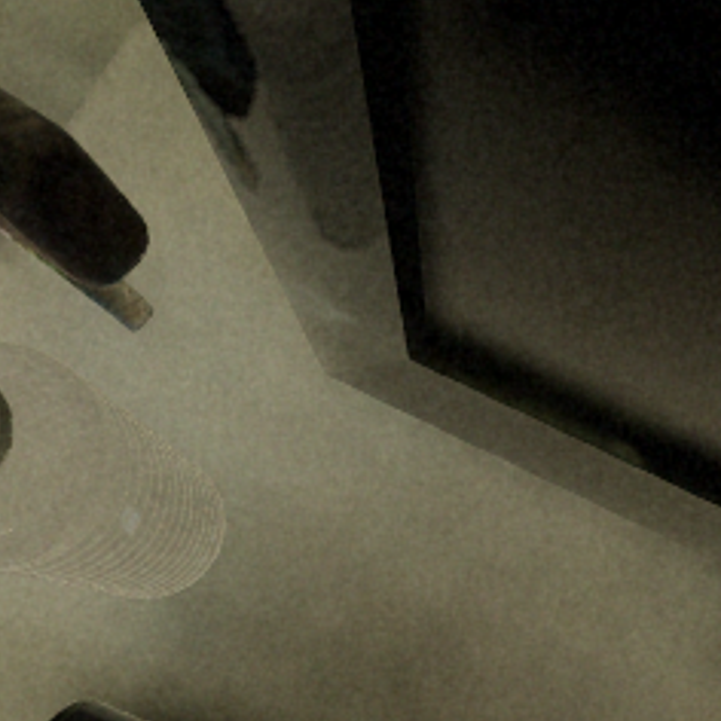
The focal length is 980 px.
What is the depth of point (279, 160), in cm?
18.6
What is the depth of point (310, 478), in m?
0.41
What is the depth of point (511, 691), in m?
0.40
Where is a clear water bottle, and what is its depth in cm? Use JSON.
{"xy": [111, 493], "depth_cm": 26.5}
